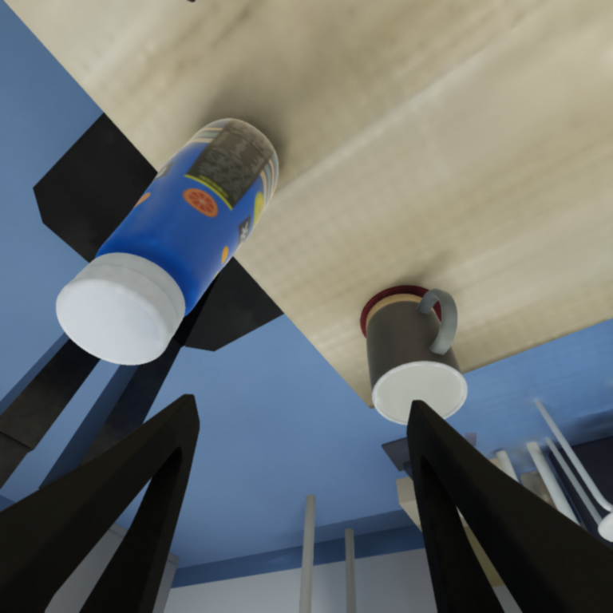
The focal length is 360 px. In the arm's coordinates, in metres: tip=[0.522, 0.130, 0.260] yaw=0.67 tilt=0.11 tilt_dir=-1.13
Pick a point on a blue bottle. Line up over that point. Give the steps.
Blue bottle: pixel (232, 155)
Spot straight below the gripper: (322, 175)
Offset right in the image ≈ -0.053 m
Offset up in the image ≈ 0.037 m
Image right, in the arm's axes = (cos(yaw), sin(yaw)) = (cos(0.67), sin(0.67)) = (0.784, 0.621)
Image up, in the arm's axes = (-sin(yaw), cos(yaw)) = (-0.621, 0.784)
Move = offset right × image right + offset up × image up = -0.053 × (0.784, 0.621) + 0.037 × (-0.621, 0.784) = (-0.065, -0.004) m
Goal = tip + move = (0.522, 0.130) + (-0.065, -0.004) = (0.457, 0.126) m
Distance to move = √((-0.065)² + (-0.004)²) = 0.065 m
Lined up to begin with (within 0.02 m)? 0.065 ≥ 0.02, so no
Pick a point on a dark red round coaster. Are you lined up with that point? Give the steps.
Dark red round coaster: pixel (373, 302)
Spot straight below the gripper: (322, 175)
Offset right in the image ≈ 0.056 m
Offset up in the image ≈ -0.127 m
Image right, in the arm's axes = (cos(yaw), sin(yaw)) = (cos(0.67), sin(0.67)) = (0.784, 0.621)
Image up, in the arm's axes = (-sin(yaw), cos(yaw)) = (-0.621, 0.784)
Move = offset right × image right + offset up × image up = 0.056 × (0.784, 0.621) + (-0.127) × (-0.621, 0.784) = (0.123, -0.065) m
Goal = tip + move = (0.522, 0.130) + (0.123, -0.065) = (0.645, 0.065) m
Distance to move = √(0.123² + (-0.065)²) = 0.139 m
Lined up (within 0.02 m)? 0.139 ≥ 0.02, so no
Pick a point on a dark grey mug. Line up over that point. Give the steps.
Dark grey mug: pixel (418, 348)
Spot straight below the gripper: (322, 175)
Offset right in the image ≈ 0.085 m
Offset up in the image ≈ -0.110 m
Image right, in the arm's axes = (cos(yaw), sin(yaw)) = (cos(0.67), sin(0.67)) = (0.784, 0.621)
Image up, in the arm's axes = (-sin(yaw), cos(yaw)) = (-0.621, 0.784)
Move = offset right × image right + offset up × image up = 0.085 × (0.784, 0.621) + (-0.110) × (-0.621, 0.784) = (0.135, -0.033) m
Goal = tip + move = (0.522, 0.130) + (0.135, -0.033) = (0.657, 0.097) m
Distance to move = √(0.135² + (-0.033)²) = 0.139 m
Lined up to begin with (within 0.02 m)? 0.139 ≥ 0.02, so no
